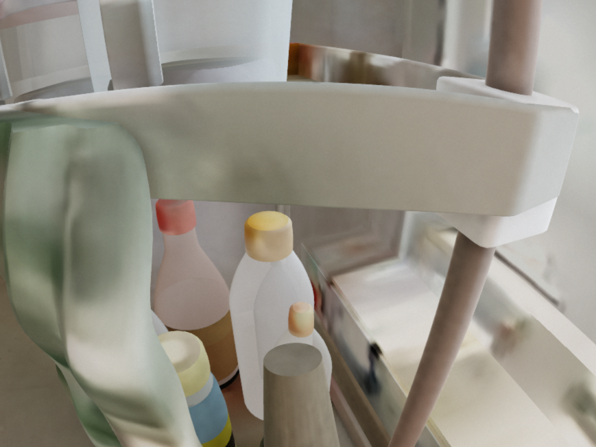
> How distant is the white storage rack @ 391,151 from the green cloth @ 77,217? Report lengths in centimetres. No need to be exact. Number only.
7
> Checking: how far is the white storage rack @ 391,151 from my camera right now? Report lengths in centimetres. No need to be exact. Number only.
9
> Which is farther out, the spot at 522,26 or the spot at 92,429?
spot at 92,429
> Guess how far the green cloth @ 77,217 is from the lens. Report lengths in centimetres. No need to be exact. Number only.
8
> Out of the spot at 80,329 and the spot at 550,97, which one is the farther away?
spot at 550,97
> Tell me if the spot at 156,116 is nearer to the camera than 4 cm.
nope
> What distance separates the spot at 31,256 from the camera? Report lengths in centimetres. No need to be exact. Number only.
8
